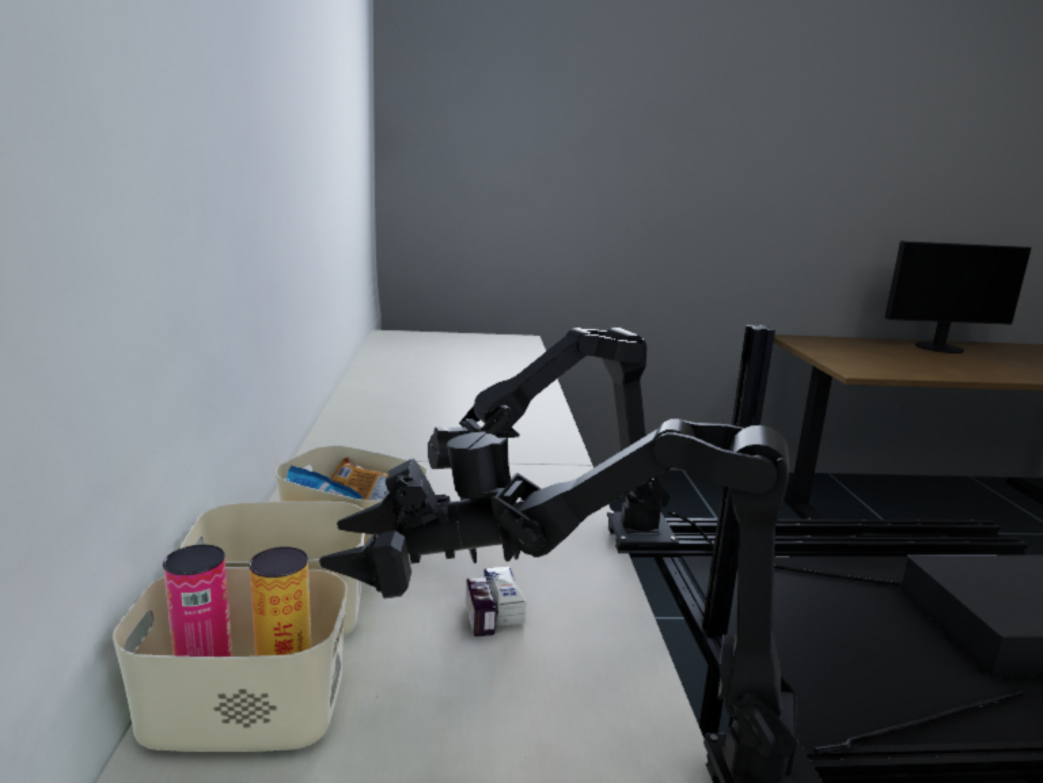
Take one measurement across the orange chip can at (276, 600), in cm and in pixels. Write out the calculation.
True span ≈ 6.6 cm
Edges: (251, 602), (309, 599)
Span in pixels = √((309 − 251)² + (602 − 599)²) = 58 px
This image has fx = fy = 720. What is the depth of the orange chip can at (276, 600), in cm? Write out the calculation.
Distance from the camera = focal length × true span ÷ span in pixels = 720 × 6.6 ÷ 58 = 81.9 cm
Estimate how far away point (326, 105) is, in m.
2.076
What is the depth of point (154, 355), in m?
0.970
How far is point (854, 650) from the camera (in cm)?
110.1
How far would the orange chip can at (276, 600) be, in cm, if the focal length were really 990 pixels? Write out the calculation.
Distance from the camera = focal length × true span ÷ span in pixels = 990 × 6.6 ÷ 58 = 112.7 cm
